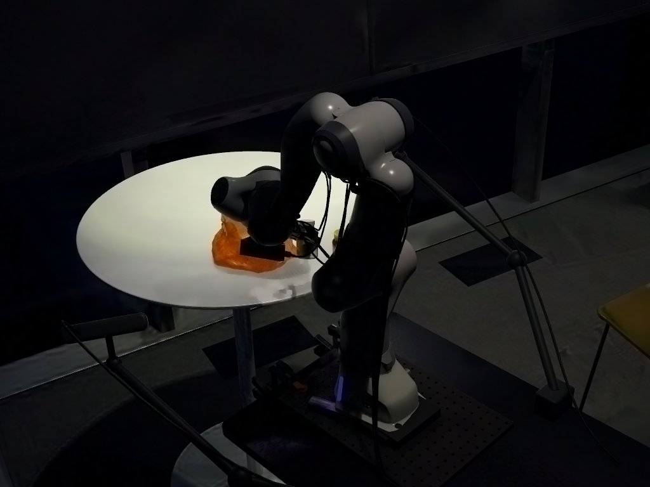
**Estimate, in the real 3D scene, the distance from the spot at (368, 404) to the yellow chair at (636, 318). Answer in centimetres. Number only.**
110

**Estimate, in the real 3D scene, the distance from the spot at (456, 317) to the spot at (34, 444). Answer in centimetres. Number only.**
181

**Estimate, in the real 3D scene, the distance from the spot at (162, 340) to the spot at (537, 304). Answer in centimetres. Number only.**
165

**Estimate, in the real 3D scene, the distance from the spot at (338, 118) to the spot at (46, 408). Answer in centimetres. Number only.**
235

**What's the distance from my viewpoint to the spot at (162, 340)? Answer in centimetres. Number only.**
388

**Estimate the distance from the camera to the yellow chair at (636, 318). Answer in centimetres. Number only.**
272

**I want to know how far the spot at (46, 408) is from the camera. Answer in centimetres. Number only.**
356

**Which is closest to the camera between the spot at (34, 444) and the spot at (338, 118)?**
spot at (338, 118)

